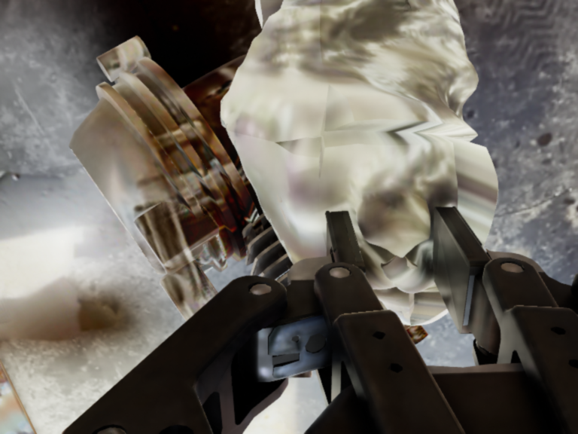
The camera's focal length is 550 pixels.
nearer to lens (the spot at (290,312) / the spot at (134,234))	The spot at (290,312)
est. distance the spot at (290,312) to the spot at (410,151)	6.8 cm
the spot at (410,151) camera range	16.5 cm
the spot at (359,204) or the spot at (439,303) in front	The spot at (359,204)
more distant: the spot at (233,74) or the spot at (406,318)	The spot at (233,74)
